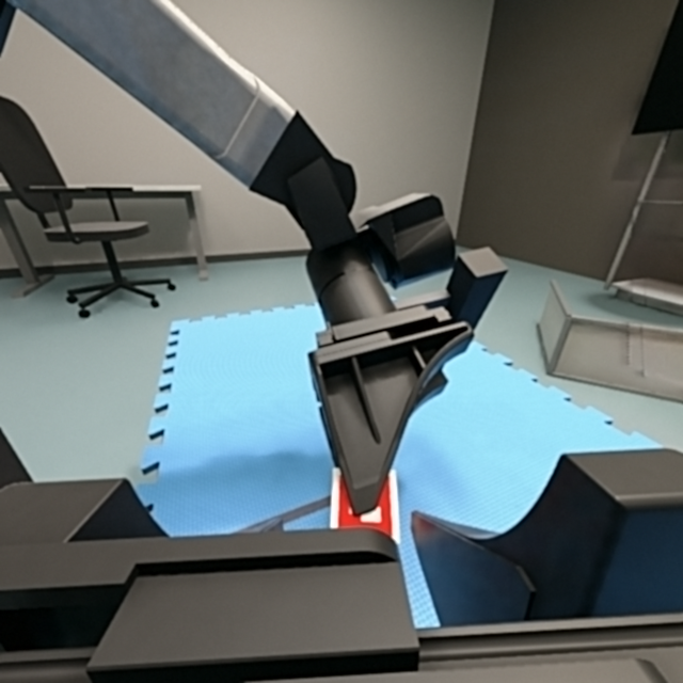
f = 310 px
lateral delta fingertips to the spot at (342, 481)
Measure in cm.
Answer:
0.2 to the left
The spot at (515, 498) sideways from the fingers: how far, in cm?
Answer:
17.7 to the right
Is it a move to the right to line the TCP up with the spot at (537, 416)? Yes or no?
Answer:
Yes
Vertical misalignment, gripper frame, to the spot at (342, 481): how much and which way, in cm?
Answer:
0.6 up
